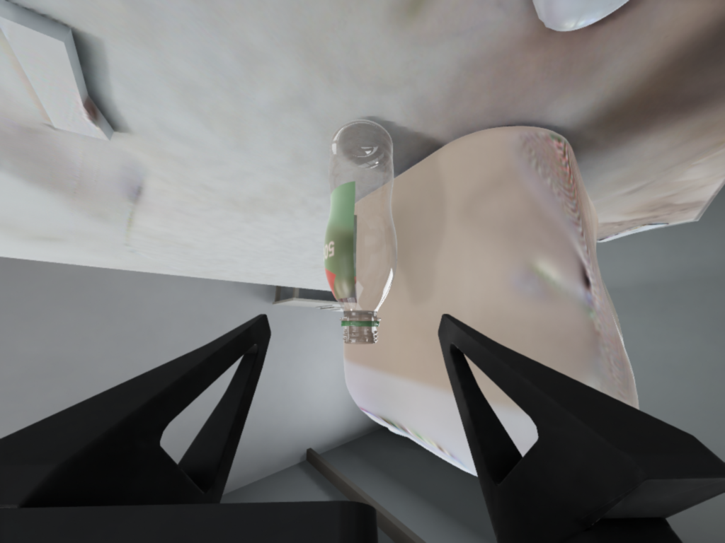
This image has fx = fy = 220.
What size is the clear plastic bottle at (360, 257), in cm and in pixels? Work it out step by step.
Real size ~ 18.3 cm
Endpoints: (360, 119), (360, 344)
Apparent size = 344 - 119 = 225 px
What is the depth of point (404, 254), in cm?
22.6
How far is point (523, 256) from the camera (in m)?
0.16
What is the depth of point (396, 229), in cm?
24.0
